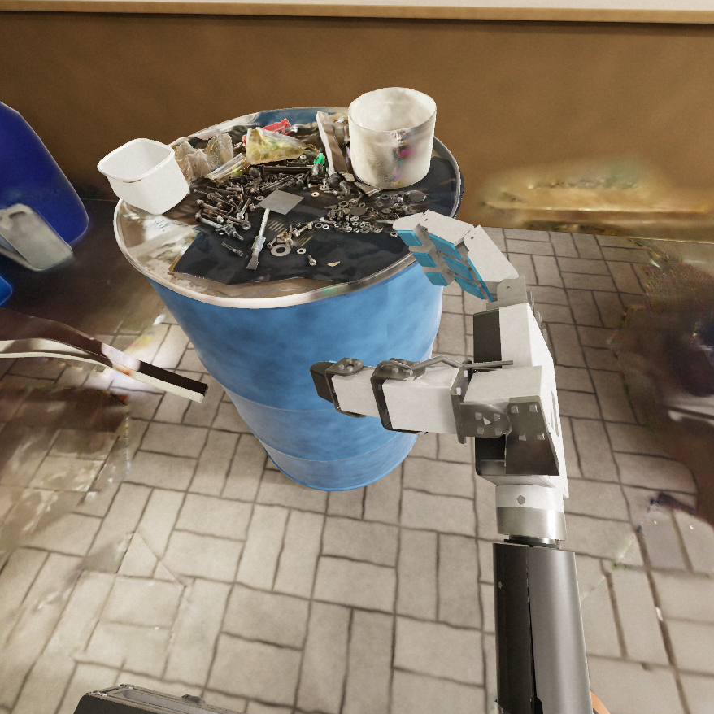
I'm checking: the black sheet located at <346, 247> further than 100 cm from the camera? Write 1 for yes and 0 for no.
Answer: 0
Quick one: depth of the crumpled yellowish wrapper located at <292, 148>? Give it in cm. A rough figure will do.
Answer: 70 cm
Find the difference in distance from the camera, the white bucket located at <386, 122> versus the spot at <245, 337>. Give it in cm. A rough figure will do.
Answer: 10 cm
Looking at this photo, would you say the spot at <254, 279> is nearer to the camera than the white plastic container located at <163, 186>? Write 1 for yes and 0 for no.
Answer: 1
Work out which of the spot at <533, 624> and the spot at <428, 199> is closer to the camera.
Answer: the spot at <533, 624>
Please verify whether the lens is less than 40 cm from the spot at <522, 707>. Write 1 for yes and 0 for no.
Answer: 1
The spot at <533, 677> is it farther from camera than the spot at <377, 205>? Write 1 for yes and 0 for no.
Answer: 0
